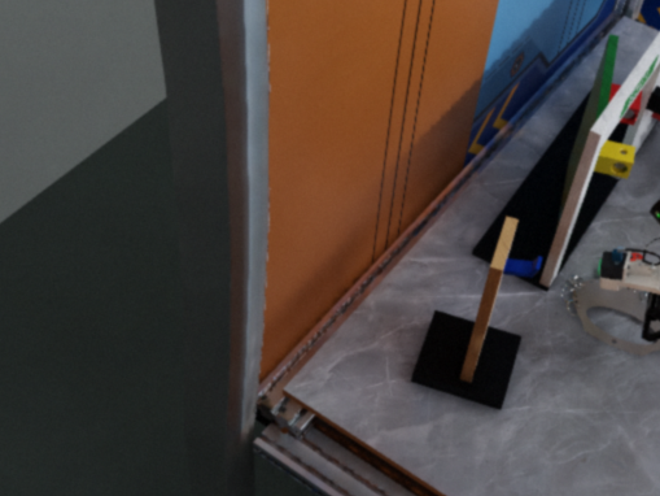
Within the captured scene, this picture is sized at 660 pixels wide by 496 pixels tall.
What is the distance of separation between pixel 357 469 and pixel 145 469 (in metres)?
0.899

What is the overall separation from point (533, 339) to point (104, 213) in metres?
1.445

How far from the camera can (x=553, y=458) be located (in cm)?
140.0

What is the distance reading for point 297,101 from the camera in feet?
3.837

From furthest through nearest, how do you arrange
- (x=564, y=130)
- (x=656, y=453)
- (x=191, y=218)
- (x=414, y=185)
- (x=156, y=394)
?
(x=156, y=394)
(x=564, y=130)
(x=414, y=185)
(x=656, y=453)
(x=191, y=218)

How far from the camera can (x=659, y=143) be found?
5.978 feet

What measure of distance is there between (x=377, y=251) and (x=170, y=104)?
0.684 meters

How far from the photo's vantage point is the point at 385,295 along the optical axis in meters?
1.567

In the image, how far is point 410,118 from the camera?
148.3 cm

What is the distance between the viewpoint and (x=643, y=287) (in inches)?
54.92

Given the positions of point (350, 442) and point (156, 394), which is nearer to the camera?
point (350, 442)

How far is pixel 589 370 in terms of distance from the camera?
4.914ft

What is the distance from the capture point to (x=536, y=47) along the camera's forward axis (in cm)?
181.3

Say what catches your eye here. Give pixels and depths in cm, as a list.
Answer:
- grey keyring (632,301): 157.3 cm
- wooden stand (449,353): 147.6 cm

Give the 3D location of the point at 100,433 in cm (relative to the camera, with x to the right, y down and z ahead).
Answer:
(-49.3, 39.7, 224.8)

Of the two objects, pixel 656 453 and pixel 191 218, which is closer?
pixel 191 218

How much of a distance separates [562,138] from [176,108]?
37.72 inches

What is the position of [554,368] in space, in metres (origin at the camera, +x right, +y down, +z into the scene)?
(0.322, 0.172, 1.497)
